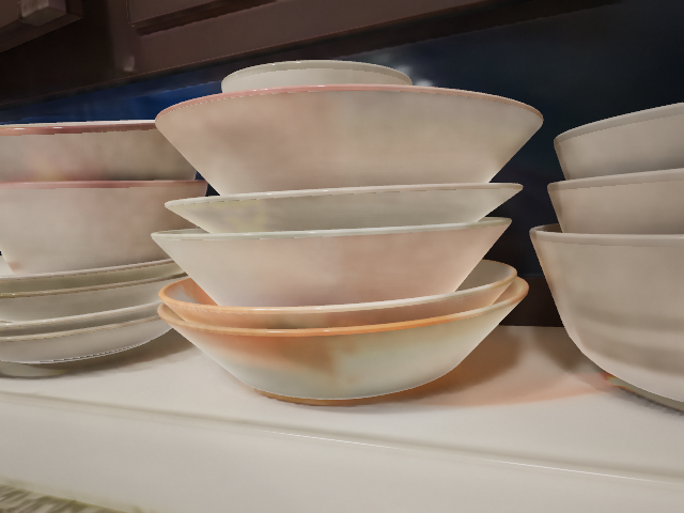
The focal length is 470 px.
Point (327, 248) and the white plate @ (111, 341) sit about 0.19 metres from each other.
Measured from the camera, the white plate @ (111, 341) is 0.29 metres away.
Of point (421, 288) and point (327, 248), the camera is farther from point (421, 288).
